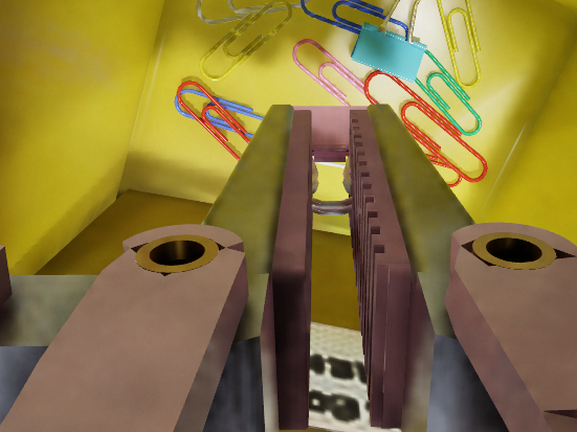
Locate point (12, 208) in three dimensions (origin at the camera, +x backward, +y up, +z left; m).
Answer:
(-0.126, 0.001, 0.055)

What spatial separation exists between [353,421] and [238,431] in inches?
3.26

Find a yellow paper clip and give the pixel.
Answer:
(473,25)

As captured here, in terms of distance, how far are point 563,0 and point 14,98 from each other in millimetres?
141

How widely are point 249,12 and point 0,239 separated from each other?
0.096 metres

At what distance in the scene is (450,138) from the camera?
0.637 feet

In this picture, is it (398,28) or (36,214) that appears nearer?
(36,214)

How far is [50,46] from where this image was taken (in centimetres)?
11.7

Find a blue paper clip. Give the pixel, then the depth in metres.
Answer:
(371,13), 0.177 metres

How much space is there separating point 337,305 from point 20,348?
12.5 centimetres

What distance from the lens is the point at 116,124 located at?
0.177 meters

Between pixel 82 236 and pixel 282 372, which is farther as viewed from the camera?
pixel 82 236

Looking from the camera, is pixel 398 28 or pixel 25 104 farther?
pixel 398 28

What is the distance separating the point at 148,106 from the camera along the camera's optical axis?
195 mm

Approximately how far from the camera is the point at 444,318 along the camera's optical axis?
1.78 inches

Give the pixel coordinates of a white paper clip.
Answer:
[242, 9]

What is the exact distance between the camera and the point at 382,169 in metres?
0.078

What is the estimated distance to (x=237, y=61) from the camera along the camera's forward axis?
0.616 ft

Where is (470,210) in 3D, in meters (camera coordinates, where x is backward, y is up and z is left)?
(-0.204, 0.002, -0.061)

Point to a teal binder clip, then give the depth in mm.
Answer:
(396,54), 176 mm

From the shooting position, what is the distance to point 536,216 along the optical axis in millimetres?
171

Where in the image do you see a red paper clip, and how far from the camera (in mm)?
(420, 139), 189 mm
